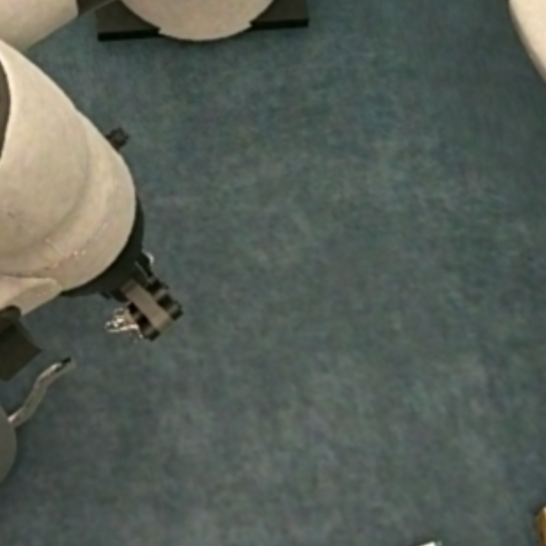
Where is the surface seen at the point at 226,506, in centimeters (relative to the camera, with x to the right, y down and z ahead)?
(-3.3, 16.4, 109.5)

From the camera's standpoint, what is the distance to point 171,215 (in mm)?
1184

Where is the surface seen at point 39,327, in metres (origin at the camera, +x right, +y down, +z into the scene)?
(-0.170, 0.039, 1.139)

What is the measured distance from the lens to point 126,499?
1.092 meters

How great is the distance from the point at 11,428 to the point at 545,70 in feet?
1.527

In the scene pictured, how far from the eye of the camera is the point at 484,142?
1.231 m

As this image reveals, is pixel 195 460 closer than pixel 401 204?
Yes

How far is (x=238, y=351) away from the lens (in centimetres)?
114.3

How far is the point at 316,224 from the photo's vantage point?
119.0 centimetres

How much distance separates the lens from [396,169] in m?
1.215

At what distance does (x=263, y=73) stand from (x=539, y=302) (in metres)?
0.286

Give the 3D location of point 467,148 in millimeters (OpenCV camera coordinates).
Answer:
(154, -99, 1228)

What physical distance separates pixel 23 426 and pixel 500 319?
0.362 meters

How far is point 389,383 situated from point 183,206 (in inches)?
8.20

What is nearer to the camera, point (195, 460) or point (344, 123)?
point (195, 460)

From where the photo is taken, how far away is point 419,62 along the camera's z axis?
125.7 cm

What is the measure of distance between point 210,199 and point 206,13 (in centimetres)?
15.0

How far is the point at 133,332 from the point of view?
1143 mm

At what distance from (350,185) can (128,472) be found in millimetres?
285

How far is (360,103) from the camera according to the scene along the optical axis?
4.058ft
